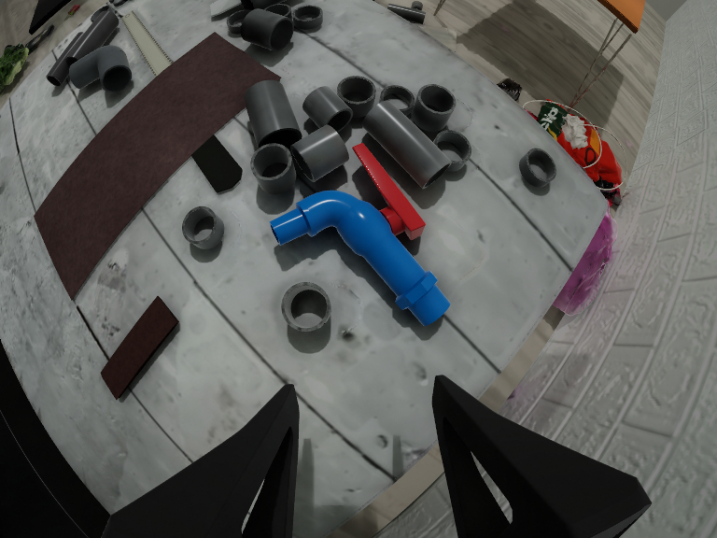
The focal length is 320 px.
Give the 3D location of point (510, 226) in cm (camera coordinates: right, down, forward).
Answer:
(10.3, -2.9, 20.0)

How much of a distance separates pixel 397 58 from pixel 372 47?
0.023m

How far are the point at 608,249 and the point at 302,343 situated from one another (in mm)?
518

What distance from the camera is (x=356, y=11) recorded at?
0.741 feet

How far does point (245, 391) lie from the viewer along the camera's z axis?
0.173 metres

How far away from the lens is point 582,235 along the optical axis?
0.668ft

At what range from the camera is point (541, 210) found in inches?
8.02

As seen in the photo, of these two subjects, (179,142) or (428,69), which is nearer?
(179,142)

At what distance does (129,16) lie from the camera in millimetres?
215

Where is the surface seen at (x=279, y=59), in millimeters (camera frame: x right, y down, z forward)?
(-62, -165, 211)

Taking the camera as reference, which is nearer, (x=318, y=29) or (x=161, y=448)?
(x=161, y=448)

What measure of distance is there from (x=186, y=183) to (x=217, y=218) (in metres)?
0.046

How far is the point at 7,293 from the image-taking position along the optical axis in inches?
6.47

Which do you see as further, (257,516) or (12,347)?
(12,347)

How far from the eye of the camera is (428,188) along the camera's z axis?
7.87 inches

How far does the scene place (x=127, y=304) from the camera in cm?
17.5

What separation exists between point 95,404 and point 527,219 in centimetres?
33.5
